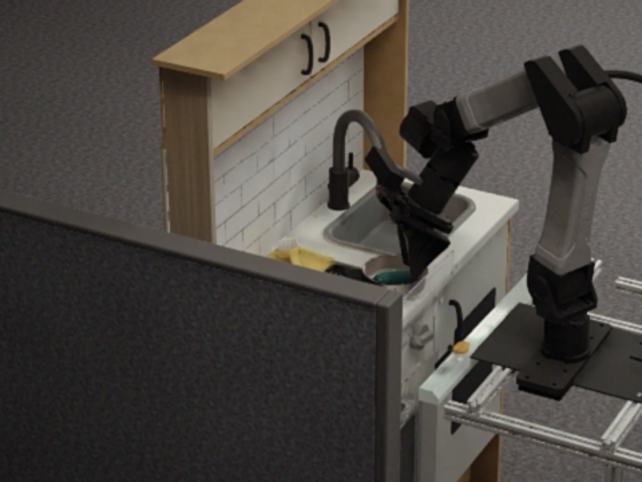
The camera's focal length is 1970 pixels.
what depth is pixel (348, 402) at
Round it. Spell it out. Two hundred fifty-five centimetres.
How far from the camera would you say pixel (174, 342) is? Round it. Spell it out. Two hundred sixty-five centimetres.
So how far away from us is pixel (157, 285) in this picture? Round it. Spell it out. Two hundred sixty-two centimetres.
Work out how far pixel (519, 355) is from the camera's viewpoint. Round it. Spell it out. Two hundred seventy-eight centimetres.
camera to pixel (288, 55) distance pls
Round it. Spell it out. Two hundred eighty-five centimetres.
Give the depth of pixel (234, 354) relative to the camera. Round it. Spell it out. Two hundred sixty-one centimetres.
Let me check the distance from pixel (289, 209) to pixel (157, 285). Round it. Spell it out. Fifty-three centimetres.
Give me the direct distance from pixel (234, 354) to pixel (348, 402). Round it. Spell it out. Seventeen centimetres.
